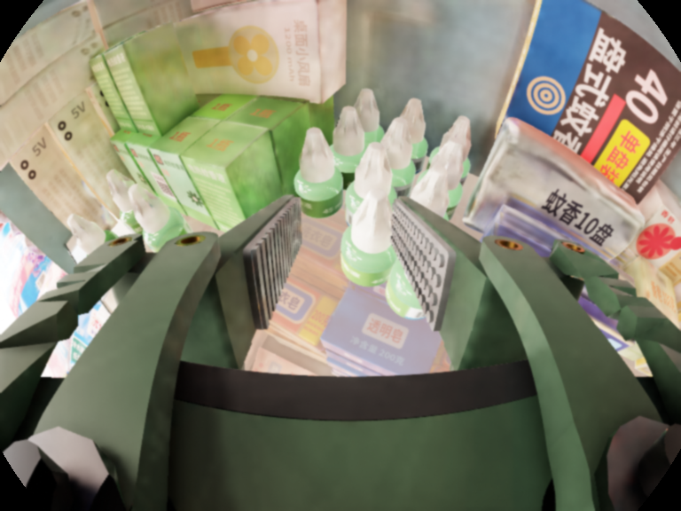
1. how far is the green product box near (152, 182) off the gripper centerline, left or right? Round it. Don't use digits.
left: seven inches
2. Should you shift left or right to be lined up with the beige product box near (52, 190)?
left
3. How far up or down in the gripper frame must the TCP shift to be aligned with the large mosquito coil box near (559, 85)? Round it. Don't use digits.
up: four inches
